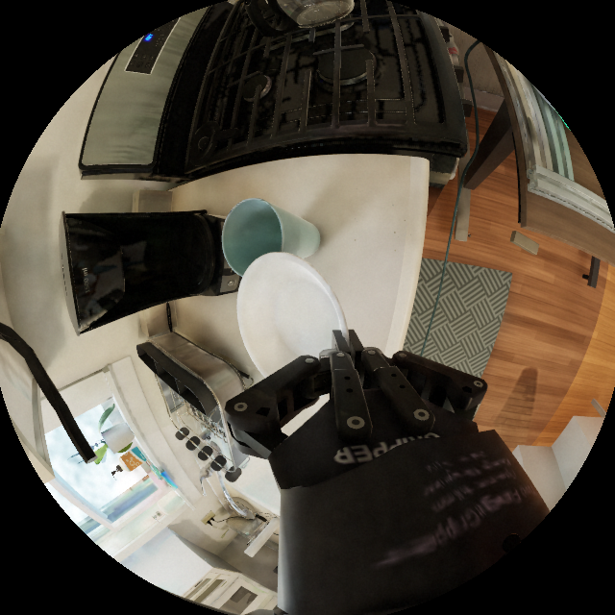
Can you tell how far the potted plant located at (113, 441) is from the camera? Relative to the camera, the potted plant located at (113, 441) sits at a depth of 0.390 m.
Tell me the depth offset from the spot at (343, 297) to the spot at (482, 151). The difference in camera distance, the spot at (482, 151) minus the spot at (343, 297), is 0.082 m.
Work out whether the black coffee maker located at (154, 265) or the spot at (310, 345) is the more distant one. Checking the black coffee maker located at (154, 265) against the spot at (310, 345), the farther from the camera turns out to be the black coffee maker located at (154, 265).
How distant is the potted plant located at (113, 441) from the black coffee maker located at (154, 265)? Measured point to point, the black coffee maker located at (154, 265) and the potted plant located at (113, 441) are 0.565 m apart.
